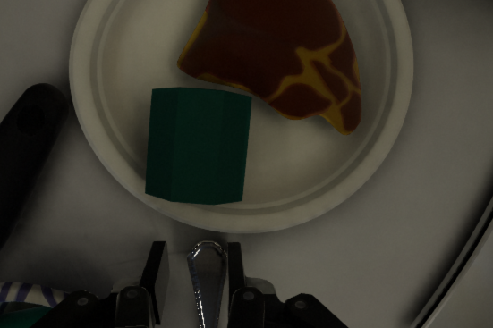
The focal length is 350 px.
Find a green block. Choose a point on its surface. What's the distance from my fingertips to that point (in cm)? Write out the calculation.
Where the fingertips would meet: at (196, 256), depth ≈ 17.1 cm
Green block: at (188, 164), depth ≈ 11.8 cm
Forward = object depth − fingertip depth = 11.8 − 17.1 = -5.3 cm
Right of the fingertips ≈ 0.0 cm
Down from the fingertips ≈ -4.1 cm
Total distance = √(forward² + right² + down²) = √((-5.3)² + 0.0² + (-4.1)²) = 6.7 cm
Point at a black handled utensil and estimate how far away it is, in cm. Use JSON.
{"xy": [13, 188], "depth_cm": 14.4}
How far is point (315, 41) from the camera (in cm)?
12.6
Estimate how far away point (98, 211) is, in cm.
17.3
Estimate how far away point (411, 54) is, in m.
0.13
